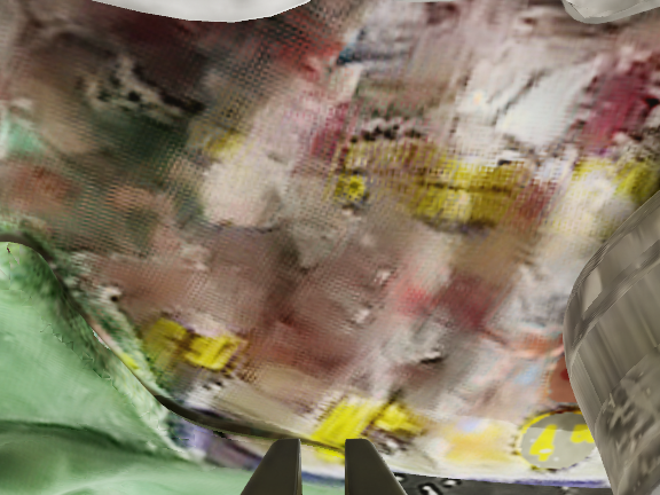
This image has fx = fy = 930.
I'm wondering how far the surface at <80, 387> is from the surface at <584, 116>.
1) 9.1 centimetres 2) 13.1 centimetres
2
How far into the scene is the surface at <449, 457>, counting from the camera?
1) 7.2 centimetres 2) 3.9 centimetres 3) 24.0 centimetres 4) 13.1 centimetres
3
Between the surface at <299, 406> and the surface at <244, 162>, how far is it?
1) 3.7 centimetres 2) 13.5 centimetres 3) 7.1 centimetres 4) 25.6 centimetres
3
What distance separates the surface at <584, 116> from the camera?
1) 18.5 centimetres 2) 29.7 centimetres
1
